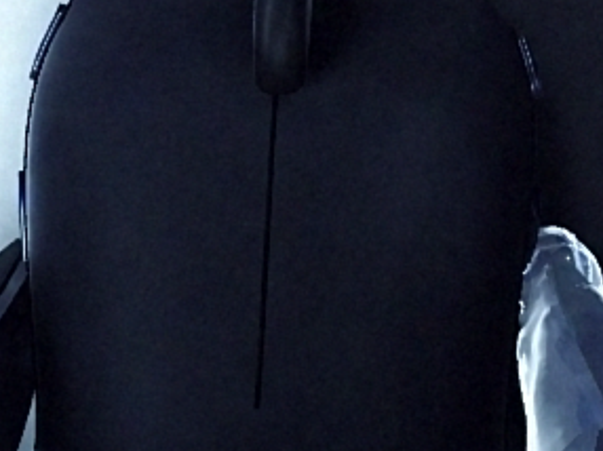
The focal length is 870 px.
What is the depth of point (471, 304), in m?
0.097
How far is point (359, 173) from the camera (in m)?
0.096
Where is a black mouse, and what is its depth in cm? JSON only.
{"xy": [211, 171], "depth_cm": 9.6}
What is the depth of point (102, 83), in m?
0.102
